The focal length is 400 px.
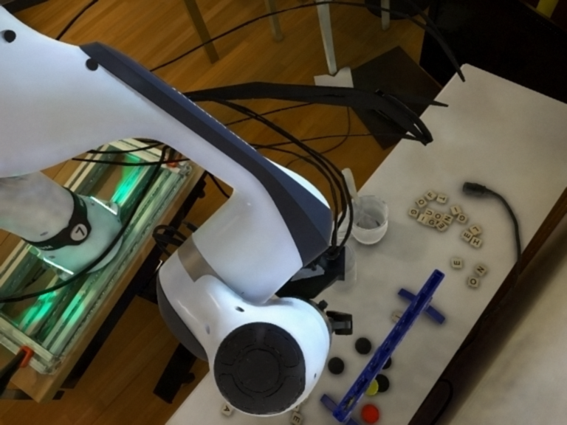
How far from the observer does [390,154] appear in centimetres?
99.3

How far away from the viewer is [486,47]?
4.580 ft

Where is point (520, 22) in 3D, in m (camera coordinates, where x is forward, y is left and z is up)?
(1.210, -0.717, 0.575)

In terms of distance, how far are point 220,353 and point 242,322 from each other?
0.027 metres

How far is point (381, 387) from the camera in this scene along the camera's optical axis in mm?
766

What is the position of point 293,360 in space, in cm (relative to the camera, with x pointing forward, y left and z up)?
(29.2, -0.7, -10.8)

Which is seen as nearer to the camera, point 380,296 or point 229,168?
point 229,168

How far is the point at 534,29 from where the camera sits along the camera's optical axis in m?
1.182

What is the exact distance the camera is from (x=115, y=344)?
5.090 feet

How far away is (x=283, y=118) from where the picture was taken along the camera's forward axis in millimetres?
1882

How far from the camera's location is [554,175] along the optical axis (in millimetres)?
890

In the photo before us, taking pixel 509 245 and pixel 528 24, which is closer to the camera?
pixel 509 245

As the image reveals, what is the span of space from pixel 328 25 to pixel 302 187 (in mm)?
1593

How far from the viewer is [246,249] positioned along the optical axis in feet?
1.111

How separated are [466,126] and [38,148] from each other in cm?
96.0

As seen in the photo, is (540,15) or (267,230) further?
(540,15)

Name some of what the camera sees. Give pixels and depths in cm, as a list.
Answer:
- black power cord (472,190): 88.4 cm
- chair (324,21): 169.1 cm

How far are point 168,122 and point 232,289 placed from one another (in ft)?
0.481
